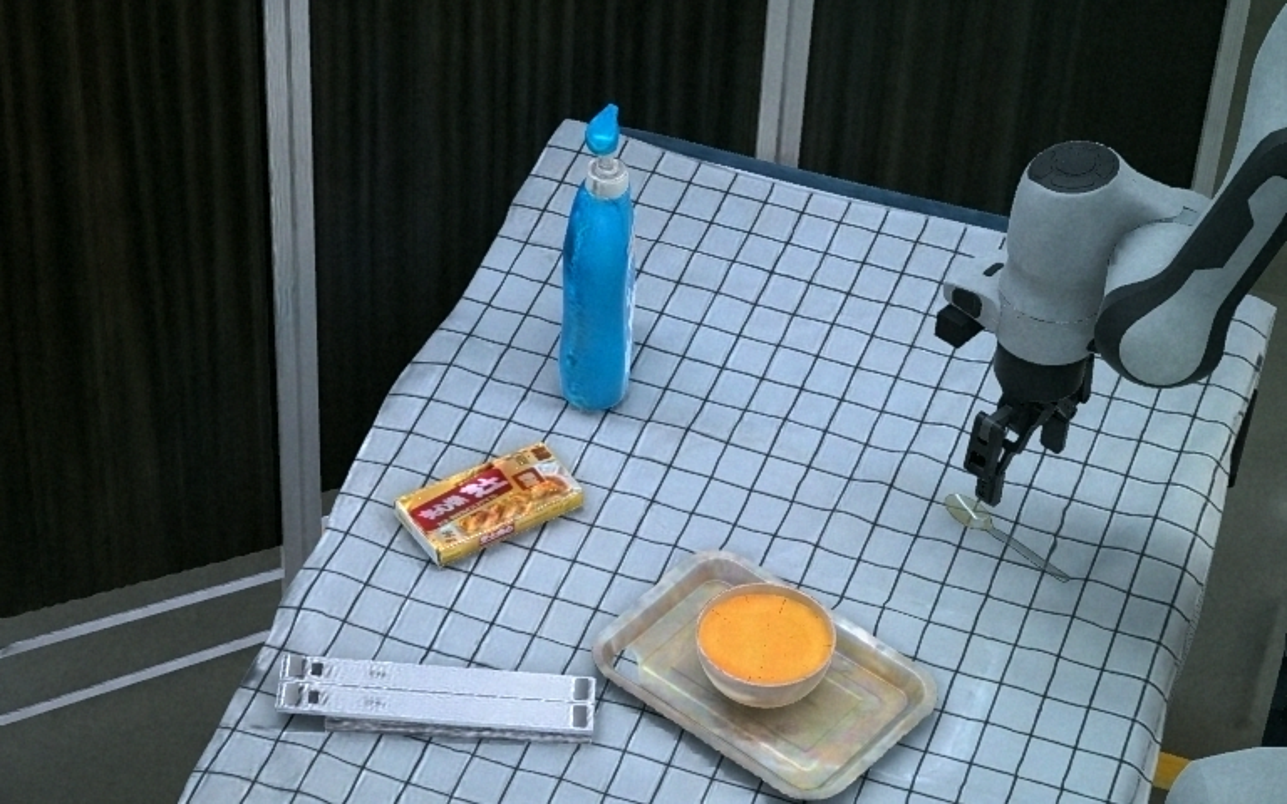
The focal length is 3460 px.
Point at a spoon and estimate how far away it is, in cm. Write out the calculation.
Pixel: (954, 505)
Edge pixels: (946, 497), (1068, 579)
Span in the image = √((1068 − 946)² + (579 − 497)²) = 147 px
Real span ≈ 13.3 cm
Depth = focal length × real span / span in the image = 3460 × 13.3 / 147 = 313.0 cm
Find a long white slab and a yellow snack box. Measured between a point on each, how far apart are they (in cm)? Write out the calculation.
Long white slab: at (567, 707), depth ≈ 282.5 cm
Yellow snack box: at (436, 516), depth ≈ 297.5 cm
Difference across the image ≈ 19.0 cm
Depth difference = 297.5 − 282.5 = 15.0 cm
Distance = √(difference across the image² + depth difference²) = √(19.0² + 15.0²) = 24.2 cm
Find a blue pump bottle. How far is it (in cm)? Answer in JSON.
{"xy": [587, 340], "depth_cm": 305.8}
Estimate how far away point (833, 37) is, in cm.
359.9
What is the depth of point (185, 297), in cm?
347.0
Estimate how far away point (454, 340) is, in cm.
317.4
